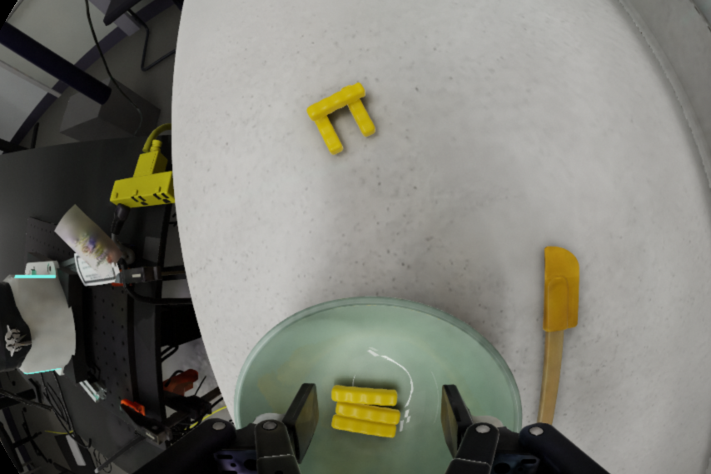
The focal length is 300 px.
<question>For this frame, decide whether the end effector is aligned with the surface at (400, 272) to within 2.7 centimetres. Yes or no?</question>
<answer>no</answer>
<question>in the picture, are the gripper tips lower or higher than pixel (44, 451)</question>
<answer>higher</answer>
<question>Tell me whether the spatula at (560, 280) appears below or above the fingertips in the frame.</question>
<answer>above</answer>
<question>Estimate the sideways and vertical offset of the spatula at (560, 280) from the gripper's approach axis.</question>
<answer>14.5 centimetres to the right and 4.7 centimetres up</answer>
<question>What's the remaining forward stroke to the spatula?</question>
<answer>8.3 centimetres</answer>
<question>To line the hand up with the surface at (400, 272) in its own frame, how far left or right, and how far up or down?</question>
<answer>1.3 centimetres to the right and 5.5 centimetres up</answer>
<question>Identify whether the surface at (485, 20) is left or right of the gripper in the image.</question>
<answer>right</answer>
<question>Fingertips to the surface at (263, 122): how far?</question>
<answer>24.2 centimetres</answer>
